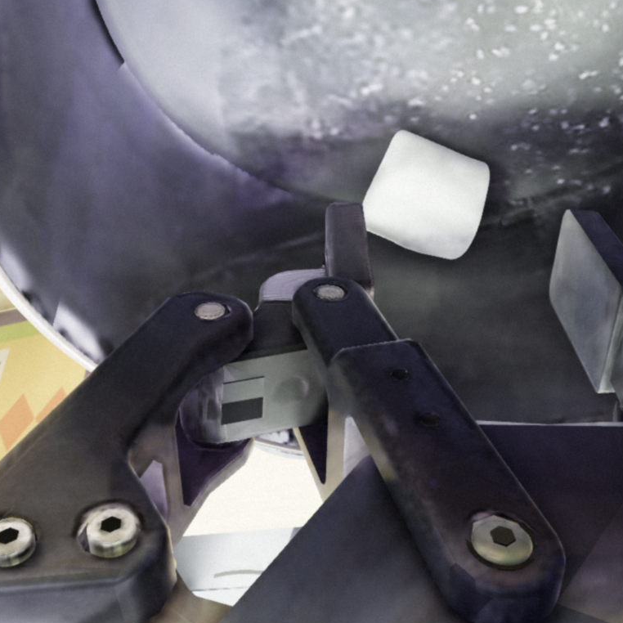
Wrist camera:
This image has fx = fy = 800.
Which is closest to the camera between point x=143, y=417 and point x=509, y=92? point x=143, y=417
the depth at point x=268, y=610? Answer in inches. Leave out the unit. 3.0
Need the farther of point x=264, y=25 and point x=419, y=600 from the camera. point x=264, y=25
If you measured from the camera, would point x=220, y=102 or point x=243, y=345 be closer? point x=243, y=345
